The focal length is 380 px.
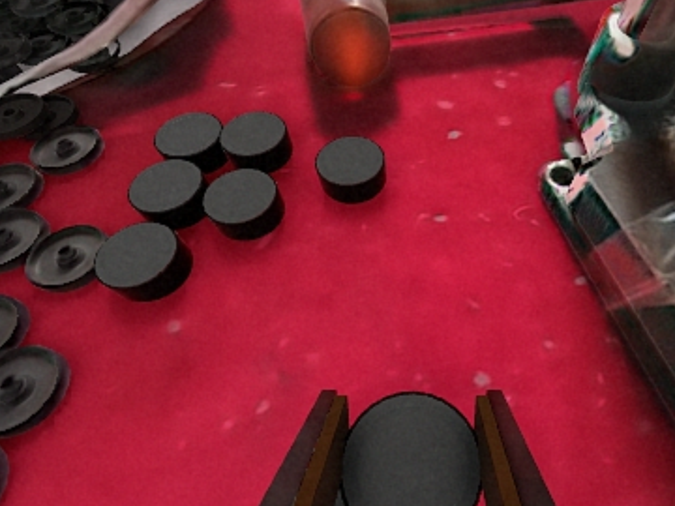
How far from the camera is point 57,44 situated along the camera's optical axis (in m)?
0.314

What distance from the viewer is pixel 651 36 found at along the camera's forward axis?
146mm

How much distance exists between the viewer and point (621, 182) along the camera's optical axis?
0.139m

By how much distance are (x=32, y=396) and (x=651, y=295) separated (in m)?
0.237

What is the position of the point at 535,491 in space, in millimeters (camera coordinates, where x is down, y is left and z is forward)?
(42, -35, 56)

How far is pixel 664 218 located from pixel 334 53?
188 millimetres

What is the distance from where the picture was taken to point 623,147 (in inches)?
5.85

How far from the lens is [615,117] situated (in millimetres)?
159

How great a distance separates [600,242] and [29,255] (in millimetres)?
254

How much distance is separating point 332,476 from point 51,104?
28.9cm

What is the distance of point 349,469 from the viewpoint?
8.6 centimetres

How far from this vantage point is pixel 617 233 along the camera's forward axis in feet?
0.426

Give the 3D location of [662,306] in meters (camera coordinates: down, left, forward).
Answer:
(0.019, -0.118, 0.112)

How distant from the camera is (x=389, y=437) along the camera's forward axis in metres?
0.088

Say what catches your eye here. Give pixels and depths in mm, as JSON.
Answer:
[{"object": "black cap", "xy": [387, 495], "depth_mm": 81}, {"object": "mallet", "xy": [353, 10], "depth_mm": 213}]
